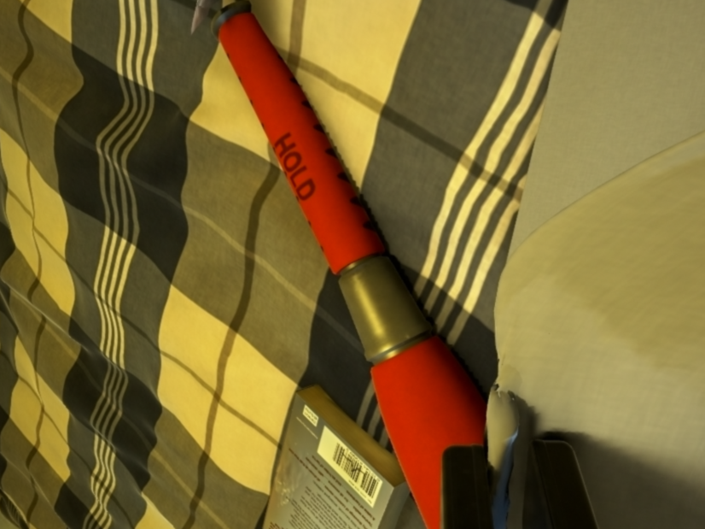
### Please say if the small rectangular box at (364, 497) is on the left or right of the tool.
Left

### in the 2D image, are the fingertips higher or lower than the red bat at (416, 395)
Lower

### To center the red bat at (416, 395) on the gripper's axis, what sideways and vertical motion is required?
2.0 cm to the left, 12.0 cm down

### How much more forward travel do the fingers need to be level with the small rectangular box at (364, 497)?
22.8 cm

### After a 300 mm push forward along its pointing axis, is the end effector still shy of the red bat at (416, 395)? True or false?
False

